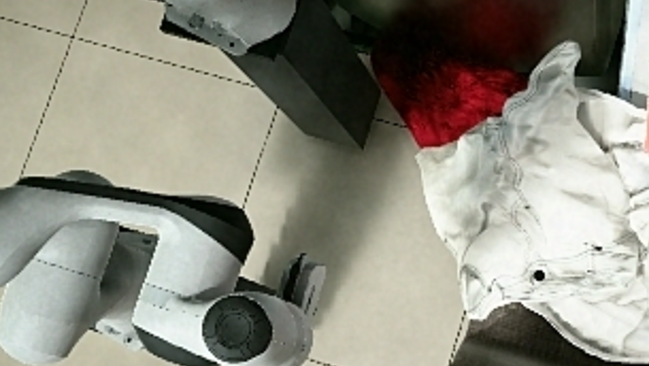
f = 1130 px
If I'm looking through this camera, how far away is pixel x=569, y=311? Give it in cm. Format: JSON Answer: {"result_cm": 172}
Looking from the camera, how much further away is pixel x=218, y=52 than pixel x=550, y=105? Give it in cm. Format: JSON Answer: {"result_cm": 99}
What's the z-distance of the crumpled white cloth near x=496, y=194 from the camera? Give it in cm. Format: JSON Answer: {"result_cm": 169}
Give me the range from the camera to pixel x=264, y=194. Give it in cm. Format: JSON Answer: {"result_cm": 256}
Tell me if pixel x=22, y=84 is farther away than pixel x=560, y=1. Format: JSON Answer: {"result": true}
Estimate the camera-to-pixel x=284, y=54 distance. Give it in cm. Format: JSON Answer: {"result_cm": 186}
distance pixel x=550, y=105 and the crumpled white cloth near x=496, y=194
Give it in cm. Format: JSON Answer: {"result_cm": 16}
